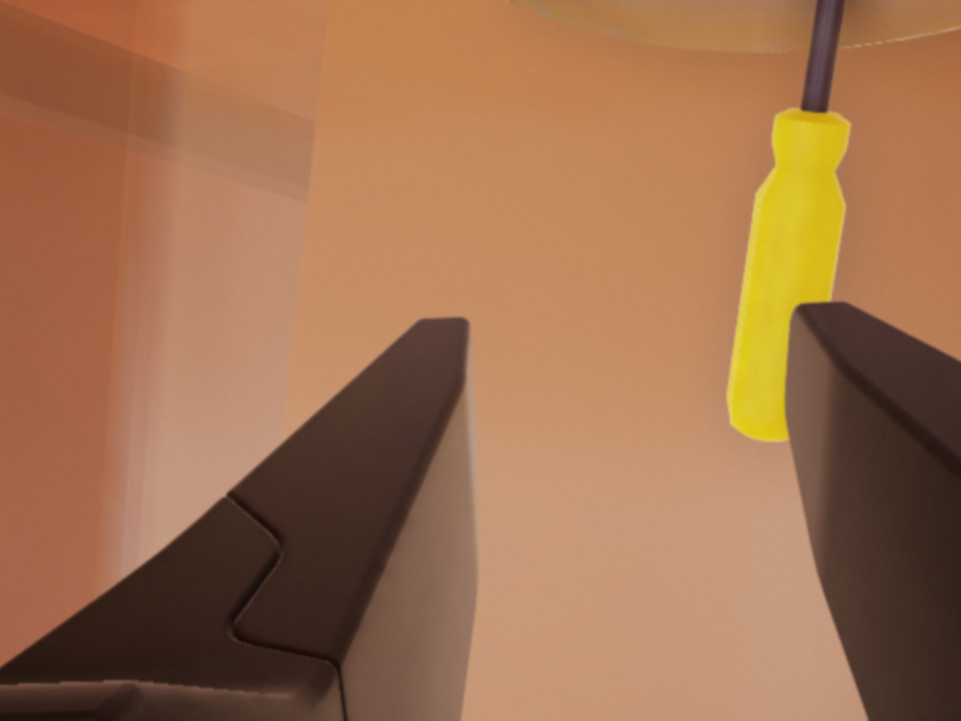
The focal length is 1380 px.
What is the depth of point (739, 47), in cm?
17.9
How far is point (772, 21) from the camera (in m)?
0.174
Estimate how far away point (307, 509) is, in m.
0.074
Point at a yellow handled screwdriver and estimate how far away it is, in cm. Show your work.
Location: (808, 176)
Opposite edges: (753, 212), (842, 226)
Size in the image = √((842 − 753)² + (226 − 212)²) = 90 px
Physical size ≈ 1.1 cm
Distance = focal length × physical size ÷ size in the image = 1380 × 1.1 ÷ 90 = 16.9 cm
